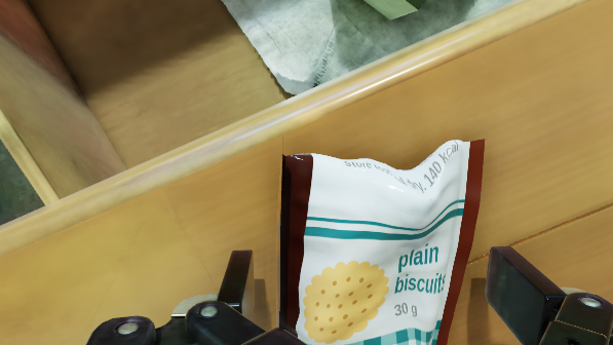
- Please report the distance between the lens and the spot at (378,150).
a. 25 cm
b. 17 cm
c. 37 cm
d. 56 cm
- b
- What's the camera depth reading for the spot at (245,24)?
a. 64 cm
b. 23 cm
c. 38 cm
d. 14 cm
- c
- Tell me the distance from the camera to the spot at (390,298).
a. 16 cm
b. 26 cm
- a
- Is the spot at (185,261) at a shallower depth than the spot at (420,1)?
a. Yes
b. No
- a
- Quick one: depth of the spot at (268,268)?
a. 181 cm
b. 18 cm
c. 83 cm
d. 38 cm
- b
